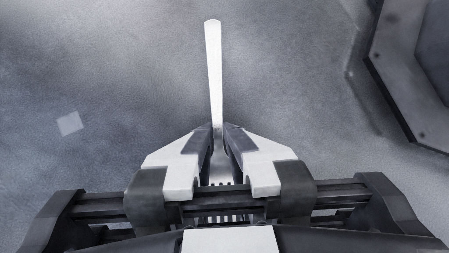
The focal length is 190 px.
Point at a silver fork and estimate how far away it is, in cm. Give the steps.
Position in the image: (215, 67)
Edge pixels: (216, 19), (221, 183)
Apparent span = √((221 - 216)² + (183 - 19)²) = 164 px
True span ≈ 14.4 cm
Distance = focal length · true span / apparent span = 190 · 14.4 / 164 = 16.7 cm
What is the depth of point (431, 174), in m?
0.19
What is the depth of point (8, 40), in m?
0.20
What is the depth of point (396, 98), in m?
0.17
